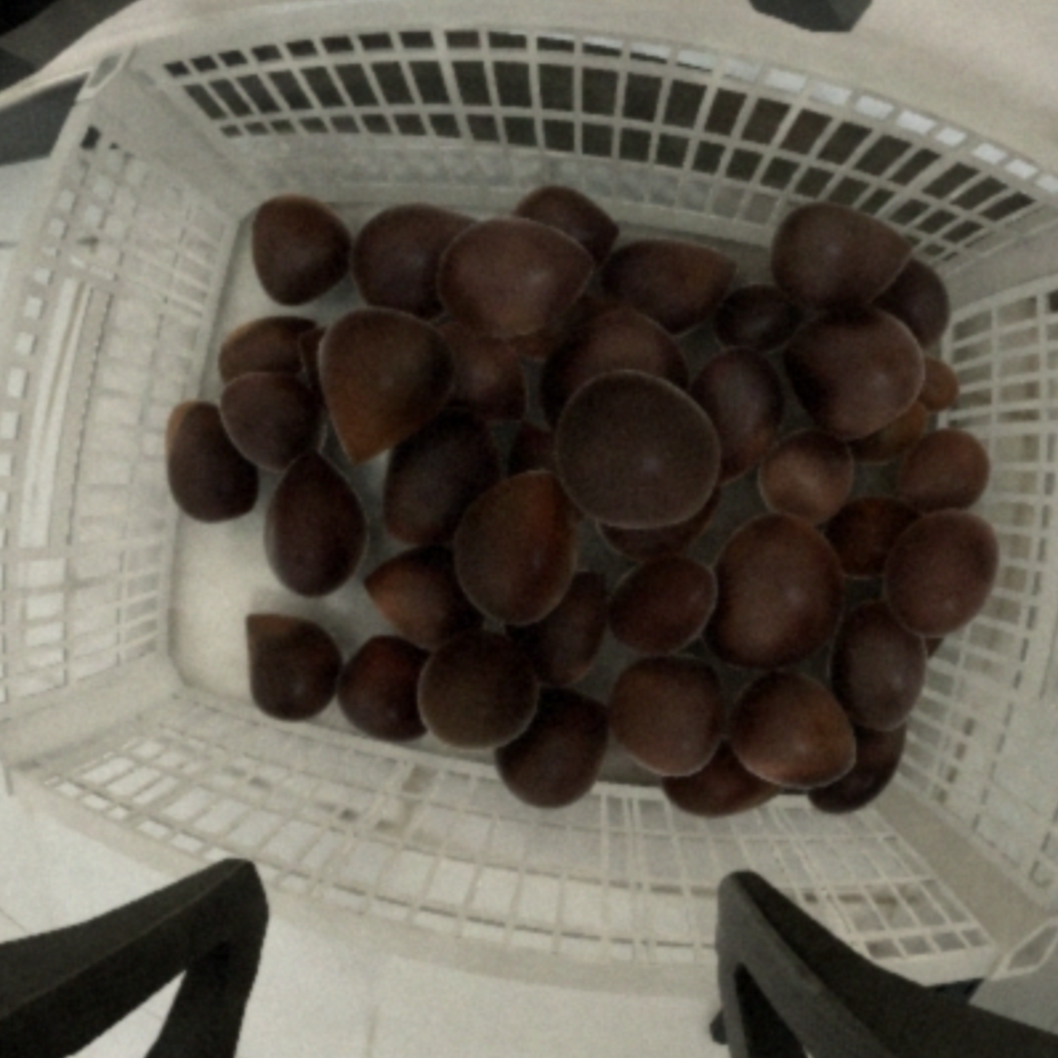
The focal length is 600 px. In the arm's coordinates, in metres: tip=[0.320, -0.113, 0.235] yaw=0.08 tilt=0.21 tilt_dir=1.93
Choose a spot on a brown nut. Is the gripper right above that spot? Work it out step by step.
Brown nut: at (386, 357)
Spot straight below the gripper: (540, 669)
Gap right in the picture ≈ -0.049 m
Gap up in the picture ≈ 0.113 m
Picture right, in the arm's axes = (cos(yaw), sin(yaw)) = (cos(0.08), sin(0.08)) = (0.997, 0.080)
Picture up, in the arm's axes = (-sin(yaw), cos(yaw)) = (-0.080, 0.997)
Move = gap right · picture right + gap up · picture up = -0.049 · (0.997, 0.080) + 0.113 · (-0.080, 0.997) = (-0.058, 0.109) m
Target = tip + move = (0.320, -0.113) + (-0.058, 0.109) = (0.262, -0.004) m
Length of the move = √((-0.058)² + 0.109²) = 0.123 m
Lined up (within 0.02 m)? 0.123 ≥ 0.02, so no
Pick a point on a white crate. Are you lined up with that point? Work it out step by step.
White crate: at (1008, 929)
Spot straight below the gripper: (540, 669)
Gap right in the picture ≈ 0.180 m
Gap up in the picture ≈ -0.096 m
Picture right, in the arm's axes = (cos(yaw), sin(yaw)) = (cos(0.08), sin(0.08)) = (0.997, 0.080)
Picture up, in the arm's axes = (-sin(yaw), cos(yaw)) = (-0.080, 0.997)
Move = gap right · picture right + gap up · picture up = 0.180 · (0.997, 0.080) + (-0.096) · (-0.080, 0.997) = (0.187, -0.081) m
Target = tip + move = (0.320, -0.113) + (0.187, -0.081) = (0.507, -0.194) m
Length of the move = √(0.187² + (-0.081)²) = 0.204 m
Lined up (within 0.02 m)? 0.204 ≥ 0.02, so no
